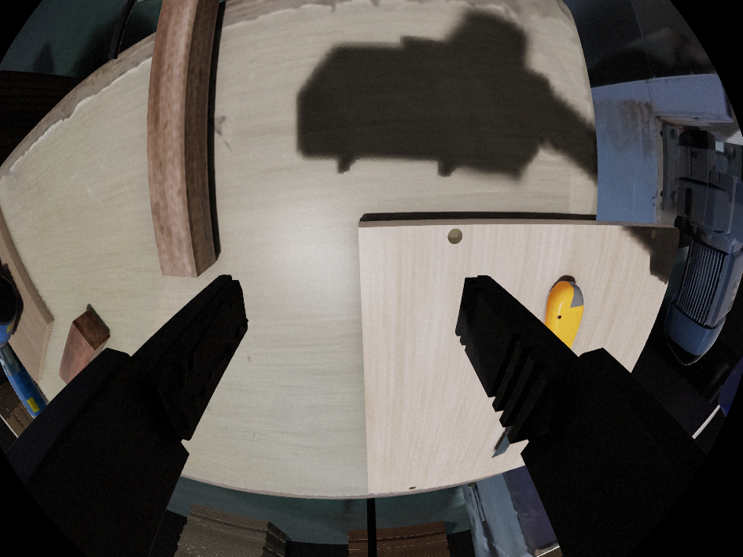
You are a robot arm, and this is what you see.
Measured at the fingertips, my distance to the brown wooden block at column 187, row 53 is 16.7 cm.
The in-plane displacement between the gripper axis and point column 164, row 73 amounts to 11.3 cm left and 9.8 cm up.
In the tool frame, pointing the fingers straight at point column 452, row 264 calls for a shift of 6.1 cm right and 2.6 cm down.
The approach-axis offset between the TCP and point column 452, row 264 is 9.4 cm.
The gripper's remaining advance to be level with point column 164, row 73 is 8.5 cm.
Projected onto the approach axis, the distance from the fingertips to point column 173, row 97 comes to 8.5 cm.
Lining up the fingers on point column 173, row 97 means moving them 10.5 cm left and 8.1 cm up.
